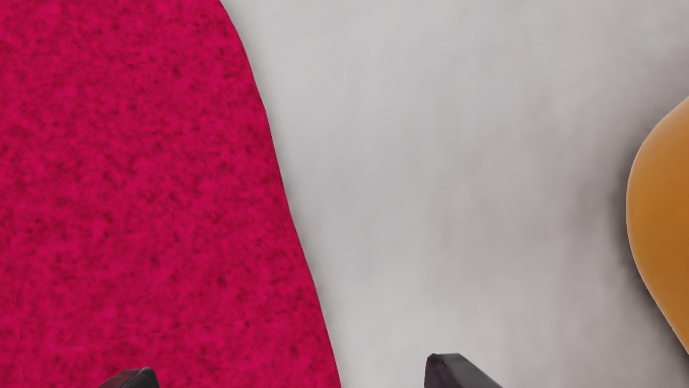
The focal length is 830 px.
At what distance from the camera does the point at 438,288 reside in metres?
0.366

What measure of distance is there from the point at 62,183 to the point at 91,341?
6.3cm

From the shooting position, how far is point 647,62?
42.7cm

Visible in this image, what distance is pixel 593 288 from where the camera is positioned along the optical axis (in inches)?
15.15

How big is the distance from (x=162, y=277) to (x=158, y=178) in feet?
0.135

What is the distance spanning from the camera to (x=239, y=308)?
0.323 metres

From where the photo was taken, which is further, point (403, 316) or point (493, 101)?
point (493, 101)

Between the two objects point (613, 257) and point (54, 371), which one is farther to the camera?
point (613, 257)

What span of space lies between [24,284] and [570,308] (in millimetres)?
235

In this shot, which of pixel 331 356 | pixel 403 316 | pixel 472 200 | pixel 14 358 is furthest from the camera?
pixel 472 200

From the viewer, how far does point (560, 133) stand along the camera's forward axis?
0.403 m

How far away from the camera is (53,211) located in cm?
31.6

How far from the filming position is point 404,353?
354 millimetres

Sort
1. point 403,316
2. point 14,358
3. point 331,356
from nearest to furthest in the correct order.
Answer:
point 14,358 < point 331,356 < point 403,316

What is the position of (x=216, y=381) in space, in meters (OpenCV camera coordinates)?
(-0.049, 0.071, 0.313)

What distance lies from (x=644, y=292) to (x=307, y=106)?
181 millimetres

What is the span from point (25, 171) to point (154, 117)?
0.055 meters

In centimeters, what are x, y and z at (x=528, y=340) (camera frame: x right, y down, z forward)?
(8.2, 6.6, 37.0)

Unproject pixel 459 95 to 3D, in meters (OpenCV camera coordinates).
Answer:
(0.055, -0.047, 0.395)

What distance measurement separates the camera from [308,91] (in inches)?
14.82

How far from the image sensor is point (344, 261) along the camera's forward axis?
359mm

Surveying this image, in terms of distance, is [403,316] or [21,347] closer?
[21,347]

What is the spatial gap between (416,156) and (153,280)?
5.28 inches
